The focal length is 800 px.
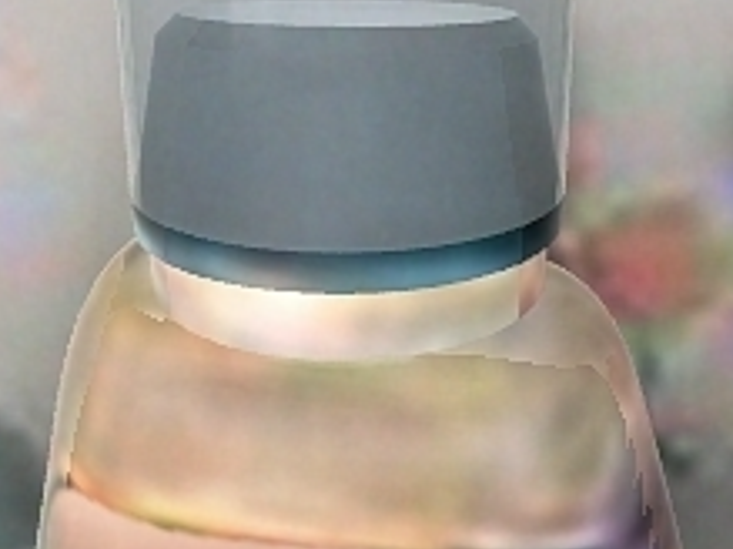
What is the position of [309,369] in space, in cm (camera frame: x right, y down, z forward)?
(-0.5, 0.8, 7.6)

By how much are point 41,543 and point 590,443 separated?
0.059 meters

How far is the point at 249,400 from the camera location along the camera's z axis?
0.247 feet

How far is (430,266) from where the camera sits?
0.063 m

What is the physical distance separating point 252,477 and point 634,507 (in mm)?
38

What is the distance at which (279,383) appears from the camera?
76 mm

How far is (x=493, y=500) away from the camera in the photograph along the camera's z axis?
0.076 m

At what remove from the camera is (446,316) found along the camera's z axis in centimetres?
6.7

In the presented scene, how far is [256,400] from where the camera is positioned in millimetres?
75

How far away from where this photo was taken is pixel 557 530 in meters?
0.078

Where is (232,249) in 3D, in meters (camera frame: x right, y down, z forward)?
(-0.010, -0.002, 0.063)

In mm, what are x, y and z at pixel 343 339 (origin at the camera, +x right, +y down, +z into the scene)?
(-2, 5, 66)

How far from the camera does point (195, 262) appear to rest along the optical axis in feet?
0.216

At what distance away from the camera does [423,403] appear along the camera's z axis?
76 mm
